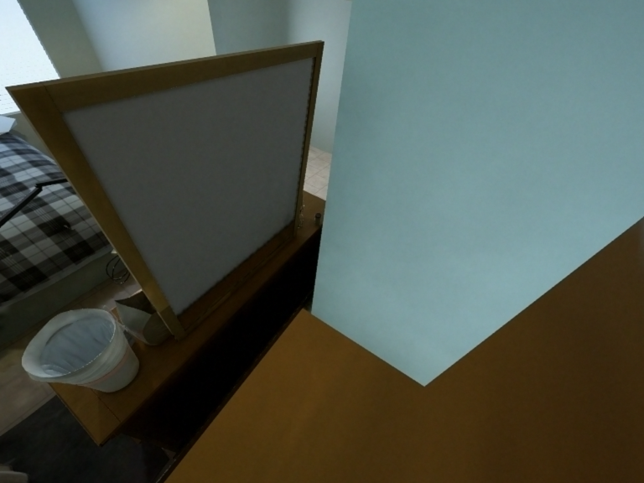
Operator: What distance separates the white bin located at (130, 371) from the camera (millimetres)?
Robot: 1038 millimetres
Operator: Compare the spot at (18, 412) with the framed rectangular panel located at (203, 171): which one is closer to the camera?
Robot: the framed rectangular panel located at (203, 171)
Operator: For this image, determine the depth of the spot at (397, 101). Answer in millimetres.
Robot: 943 millimetres
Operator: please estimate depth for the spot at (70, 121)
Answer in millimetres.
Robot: 483 millimetres
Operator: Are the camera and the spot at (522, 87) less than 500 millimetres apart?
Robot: no
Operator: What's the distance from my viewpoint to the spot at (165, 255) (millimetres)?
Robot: 858 millimetres
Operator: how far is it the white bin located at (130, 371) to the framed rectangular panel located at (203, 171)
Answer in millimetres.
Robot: 871 millimetres
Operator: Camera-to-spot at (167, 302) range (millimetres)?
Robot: 979 millimetres
